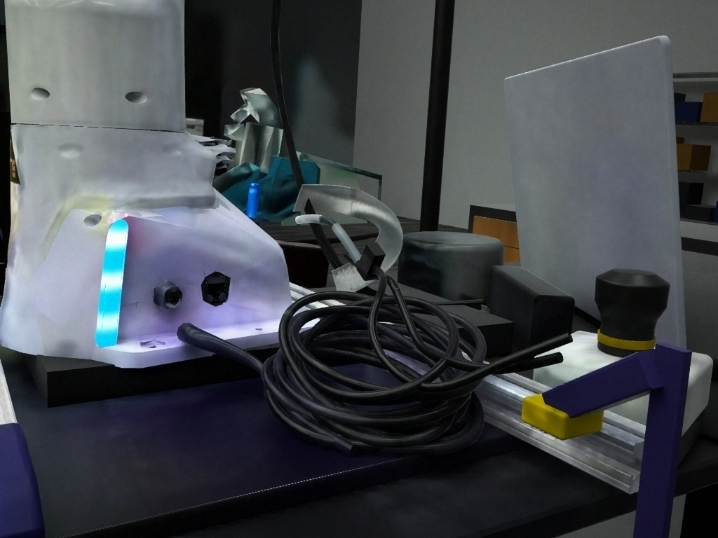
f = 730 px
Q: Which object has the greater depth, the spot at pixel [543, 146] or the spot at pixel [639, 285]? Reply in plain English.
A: It would be the spot at pixel [543, 146].
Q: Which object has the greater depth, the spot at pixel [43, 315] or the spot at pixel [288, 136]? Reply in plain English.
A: It would be the spot at pixel [288, 136].
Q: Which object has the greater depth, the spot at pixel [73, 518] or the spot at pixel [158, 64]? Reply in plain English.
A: It would be the spot at pixel [158, 64].
